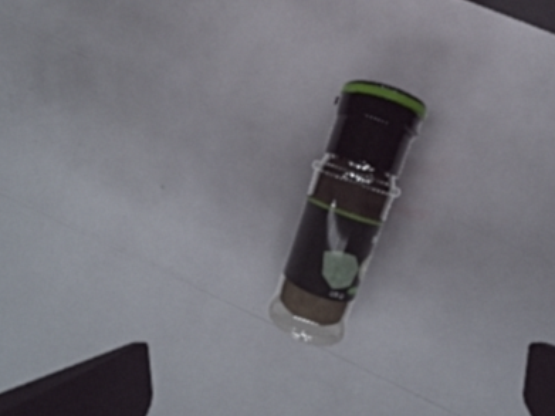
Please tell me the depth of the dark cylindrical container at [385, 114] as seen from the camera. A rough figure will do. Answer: 12 cm
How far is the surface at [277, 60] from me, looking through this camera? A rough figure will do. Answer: 17 cm
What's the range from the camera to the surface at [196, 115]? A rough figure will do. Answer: 18 cm
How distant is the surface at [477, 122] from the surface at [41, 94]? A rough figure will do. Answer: 24 cm
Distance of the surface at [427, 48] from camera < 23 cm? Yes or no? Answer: yes
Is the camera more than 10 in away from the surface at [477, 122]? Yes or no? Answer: no
